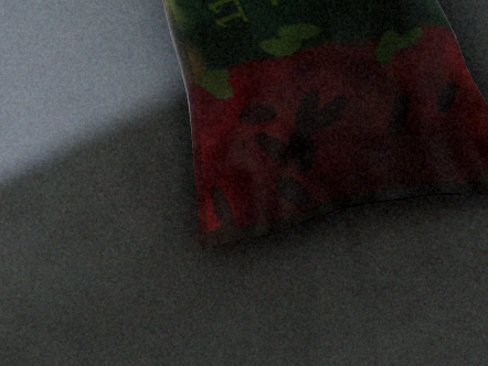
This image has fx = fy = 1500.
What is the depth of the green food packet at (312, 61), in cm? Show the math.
Real span ≈ 6.2 cm
Edges: (184, 85), (455, 36)
Apparent span = sqrt((455 - 184)^2 + (85 - 36)^2) = 275 px
Depth = focal length * real span / apparent span = 1500 * 6.2 / 275 = 33.8 cm
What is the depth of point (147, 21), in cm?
35.4
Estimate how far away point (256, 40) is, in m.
0.323
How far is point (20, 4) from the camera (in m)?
0.357
